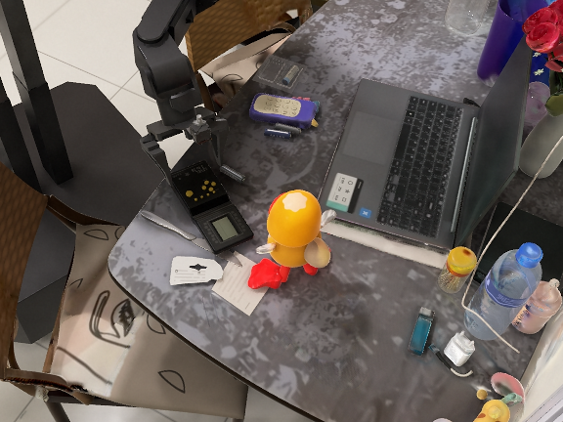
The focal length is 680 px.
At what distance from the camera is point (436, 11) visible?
5.053ft

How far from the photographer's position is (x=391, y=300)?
1093 mm

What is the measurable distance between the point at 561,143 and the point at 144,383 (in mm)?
856

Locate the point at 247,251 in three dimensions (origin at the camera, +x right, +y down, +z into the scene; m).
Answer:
(-0.056, 0.067, 1.128)

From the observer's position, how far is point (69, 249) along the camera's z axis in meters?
1.711

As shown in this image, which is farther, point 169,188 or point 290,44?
point 290,44

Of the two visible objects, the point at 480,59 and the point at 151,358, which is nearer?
the point at 151,358

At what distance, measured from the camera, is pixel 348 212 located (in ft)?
3.843

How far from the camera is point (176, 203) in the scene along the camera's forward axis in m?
1.175

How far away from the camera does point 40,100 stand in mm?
1586

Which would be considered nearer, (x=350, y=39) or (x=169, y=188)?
(x=169, y=188)

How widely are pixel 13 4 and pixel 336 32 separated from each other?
2.215 ft

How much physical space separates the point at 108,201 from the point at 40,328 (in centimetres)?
37.3

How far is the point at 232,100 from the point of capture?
52.42 inches

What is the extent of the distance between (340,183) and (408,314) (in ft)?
0.871

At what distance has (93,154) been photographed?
6.229 feet

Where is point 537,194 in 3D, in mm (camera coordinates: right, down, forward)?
(463, -29, 1244)
